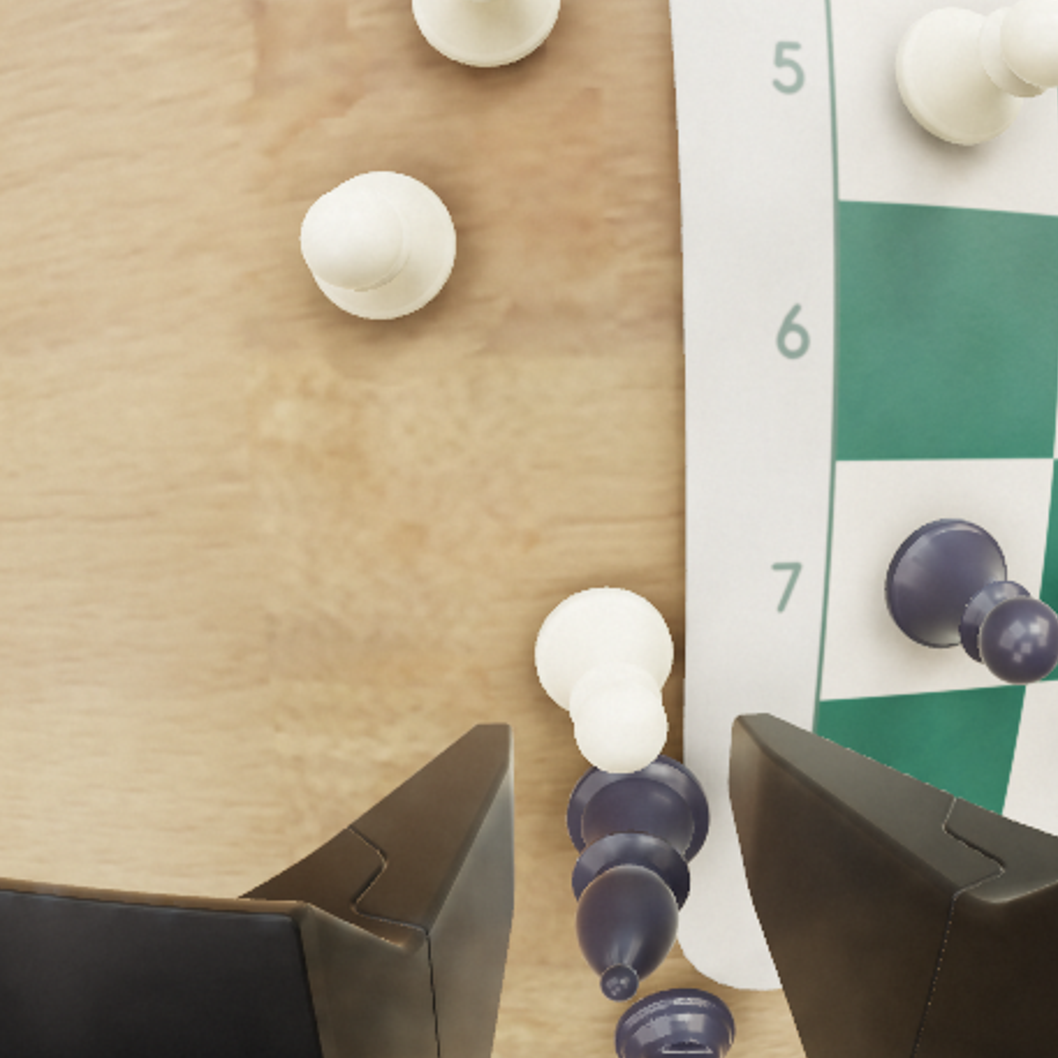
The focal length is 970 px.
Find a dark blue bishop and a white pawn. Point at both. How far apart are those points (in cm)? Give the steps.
Dark blue bishop: pixel (647, 827), depth ≈ 13.6 cm
White pawn: pixel (605, 679), depth ≈ 12.4 cm
Offset across the image ≈ 2.6 cm
Depth offset = 13.6 − 12.4 = 1.2 cm
Straight-line distance = √(offset across the image² + depth offset²) = √(2.6² + 1.2²) = 2.9 cm
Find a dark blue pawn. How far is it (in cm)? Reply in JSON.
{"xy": [952, 570], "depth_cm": 12.9}
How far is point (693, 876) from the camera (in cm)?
15.4
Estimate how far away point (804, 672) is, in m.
0.146
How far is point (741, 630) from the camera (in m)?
0.144
